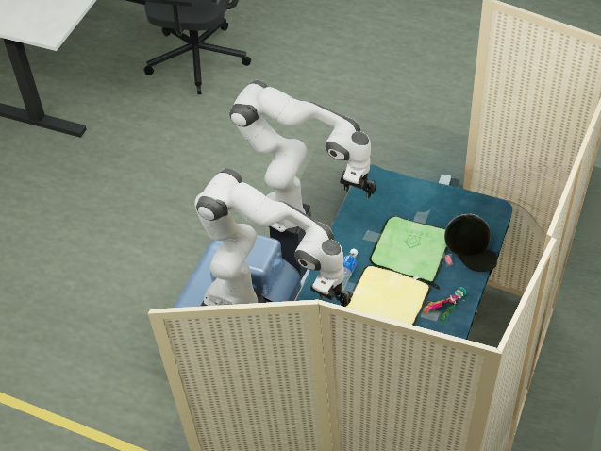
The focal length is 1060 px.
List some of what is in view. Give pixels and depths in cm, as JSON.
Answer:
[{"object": "black cap", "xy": [466, 235], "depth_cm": 443.2}, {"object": "green towel", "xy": [425, 249], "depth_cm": 452.7}, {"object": "colourful feather shuttlecock", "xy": [460, 292], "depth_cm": 434.4}]

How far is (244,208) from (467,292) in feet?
3.67

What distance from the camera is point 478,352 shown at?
3.05 m

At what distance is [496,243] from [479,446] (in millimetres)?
1335

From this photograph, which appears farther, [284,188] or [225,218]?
[284,188]

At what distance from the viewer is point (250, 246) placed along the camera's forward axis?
13.535ft

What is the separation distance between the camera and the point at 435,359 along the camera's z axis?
3.16 m

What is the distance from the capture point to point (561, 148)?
14.336ft

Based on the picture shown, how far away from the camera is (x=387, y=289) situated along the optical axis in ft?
14.43

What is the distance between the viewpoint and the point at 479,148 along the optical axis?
4621mm

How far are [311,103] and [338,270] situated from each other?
735 mm

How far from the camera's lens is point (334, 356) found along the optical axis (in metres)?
3.36

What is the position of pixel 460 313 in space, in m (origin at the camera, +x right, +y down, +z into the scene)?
(0.652, 0.358, 4.314)

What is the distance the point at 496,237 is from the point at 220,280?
1.21 metres

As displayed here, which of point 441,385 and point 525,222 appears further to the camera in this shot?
point 525,222

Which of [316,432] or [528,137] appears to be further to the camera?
[528,137]

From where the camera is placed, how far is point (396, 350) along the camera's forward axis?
10.502 ft

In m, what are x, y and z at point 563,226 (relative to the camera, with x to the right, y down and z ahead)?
(0.953, 0.005, 3.841)
